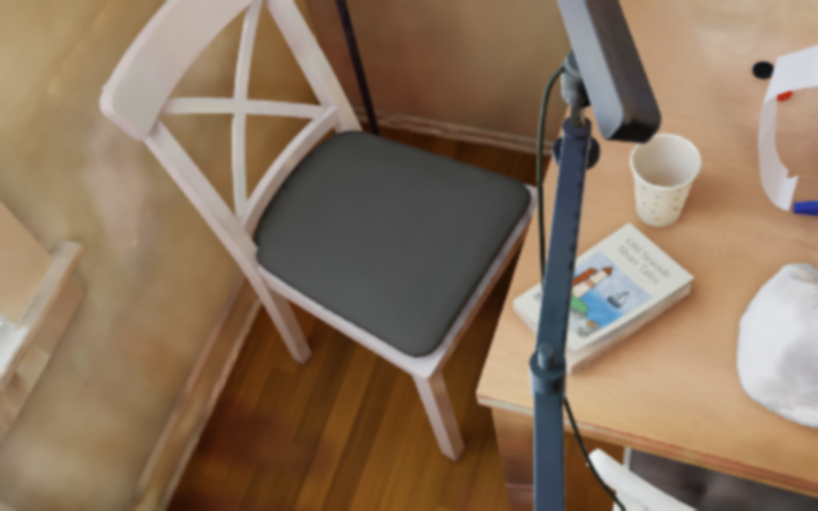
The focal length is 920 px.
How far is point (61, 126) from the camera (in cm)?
141.2
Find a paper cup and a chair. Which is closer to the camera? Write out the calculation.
Paper cup: pixel (671, 157), depth: about 123.5 cm
Chair: pixel (384, 208), depth: about 165.4 cm
Compare the depths: 123.5 < 165.4
Answer: paper cup
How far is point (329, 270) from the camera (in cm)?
160.7
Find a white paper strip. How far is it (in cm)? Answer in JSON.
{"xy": [793, 72], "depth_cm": 110.1}
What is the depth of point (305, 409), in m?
2.014
